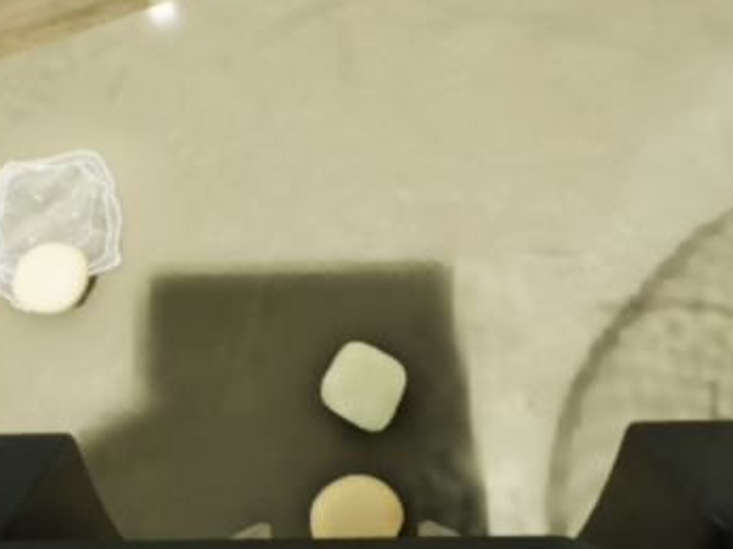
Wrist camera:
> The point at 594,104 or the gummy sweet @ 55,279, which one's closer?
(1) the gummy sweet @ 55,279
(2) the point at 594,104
1
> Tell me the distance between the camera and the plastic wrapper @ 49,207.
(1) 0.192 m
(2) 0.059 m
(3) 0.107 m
1
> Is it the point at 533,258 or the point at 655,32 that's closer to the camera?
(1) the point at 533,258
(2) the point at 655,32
1
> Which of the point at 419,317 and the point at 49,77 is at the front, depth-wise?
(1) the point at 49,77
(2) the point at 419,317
2
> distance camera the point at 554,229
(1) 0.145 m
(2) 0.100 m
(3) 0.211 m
3
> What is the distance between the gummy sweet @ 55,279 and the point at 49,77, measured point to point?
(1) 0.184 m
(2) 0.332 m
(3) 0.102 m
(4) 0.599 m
3
